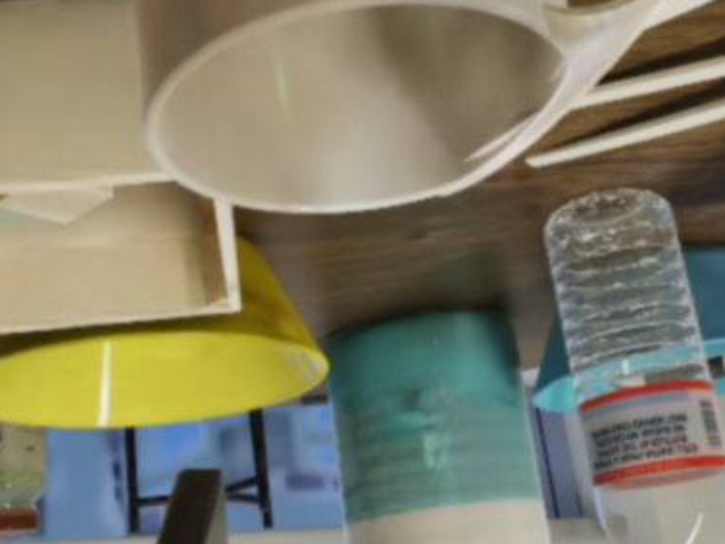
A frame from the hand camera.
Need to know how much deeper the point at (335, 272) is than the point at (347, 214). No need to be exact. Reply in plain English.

Relative to the camera, the point at (335, 272) is deeper than the point at (347, 214) by 8 centimetres.

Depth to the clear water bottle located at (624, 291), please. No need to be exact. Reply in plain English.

Seen from the camera, the clear water bottle located at (624, 291) lies at a depth of 48 centimetres.

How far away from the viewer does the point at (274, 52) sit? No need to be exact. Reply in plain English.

From the look of it, the point at (274, 52) is 23 centimetres from the camera.

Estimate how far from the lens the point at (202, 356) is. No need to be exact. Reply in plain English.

In this image, the depth of the point at (202, 356) is roughly 56 centimetres.

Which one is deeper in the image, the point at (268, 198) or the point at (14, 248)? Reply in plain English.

Checking the point at (14, 248) against the point at (268, 198), the farther from the camera turns out to be the point at (14, 248).

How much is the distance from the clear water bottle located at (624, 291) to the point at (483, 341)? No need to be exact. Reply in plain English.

A straight line from the clear water bottle located at (624, 291) to the point at (483, 341) would be 18 centimetres long.

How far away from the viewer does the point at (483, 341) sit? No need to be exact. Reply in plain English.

In this image, the depth of the point at (483, 341) is roughly 65 centimetres.

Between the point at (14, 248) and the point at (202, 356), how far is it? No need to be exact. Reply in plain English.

In the real scene, the point at (202, 356) and the point at (14, 248) are separated by 17 centimetres, point to point.

